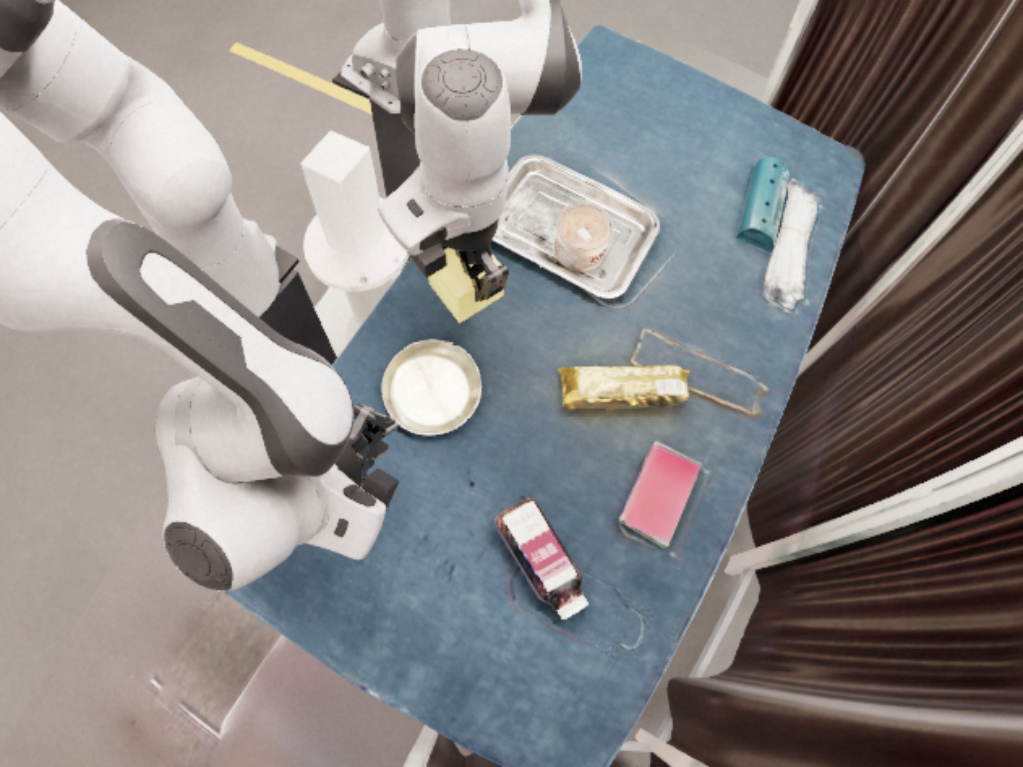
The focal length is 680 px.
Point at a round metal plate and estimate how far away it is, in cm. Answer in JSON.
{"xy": [423, 396], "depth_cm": 90.6}
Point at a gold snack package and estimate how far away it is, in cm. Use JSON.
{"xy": [647, 393], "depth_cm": 86.5}
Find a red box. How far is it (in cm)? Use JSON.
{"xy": [676, 477], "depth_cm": 84.3}
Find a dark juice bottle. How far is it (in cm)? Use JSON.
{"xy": [514, 529], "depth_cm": 77.8}
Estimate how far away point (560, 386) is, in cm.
91.6
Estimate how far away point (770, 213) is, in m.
1.009
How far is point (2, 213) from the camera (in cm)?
33.9
